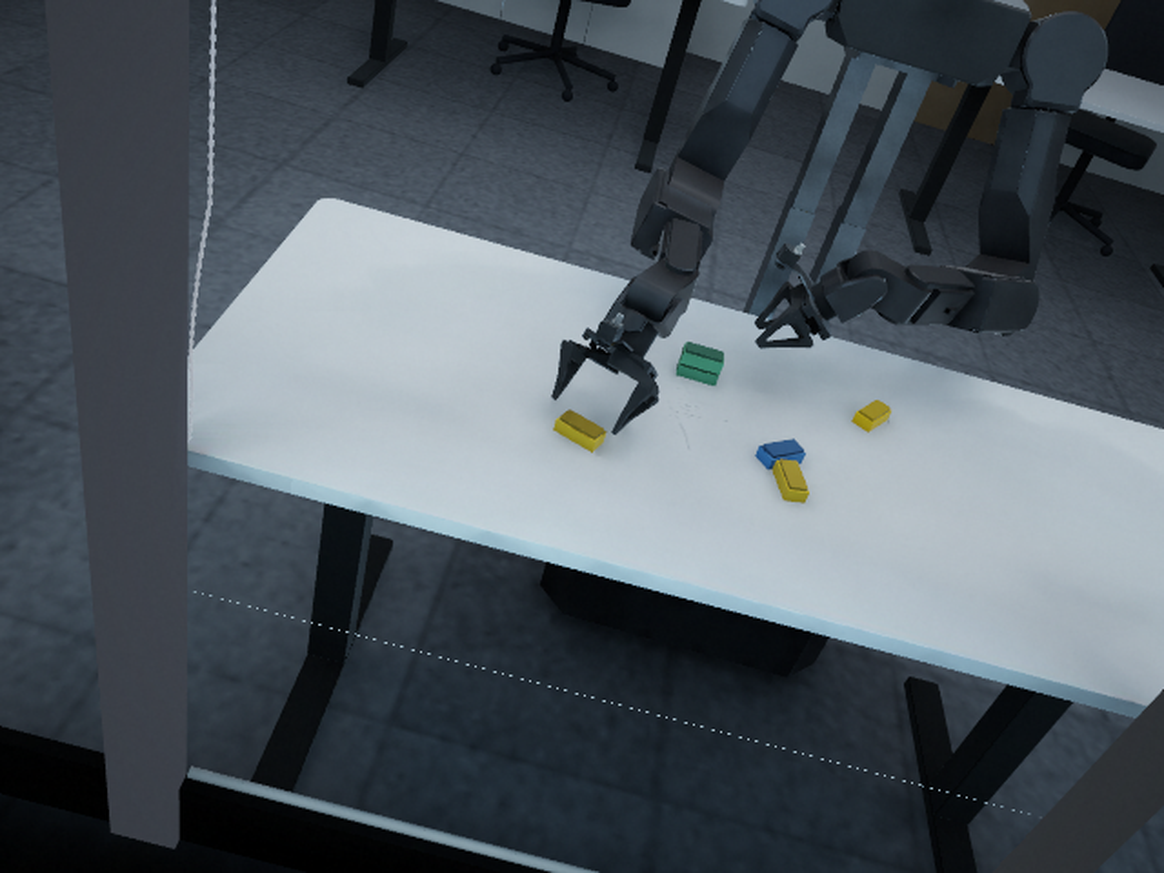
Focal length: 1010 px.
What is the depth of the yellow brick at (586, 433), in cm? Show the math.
Actual size: about 6.9 cm
Endpoints: (558, 417), (602, 443)
Size in pixels = sqrt((602 - 558)^2 + (443 - 417)^2) = 51 px
Depth = focal length * actual size / size in pixels = 1010 * 6.9 / 51 = 136.6 cm
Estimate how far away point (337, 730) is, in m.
1.78
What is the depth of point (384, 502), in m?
1.18
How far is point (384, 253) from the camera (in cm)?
162.4
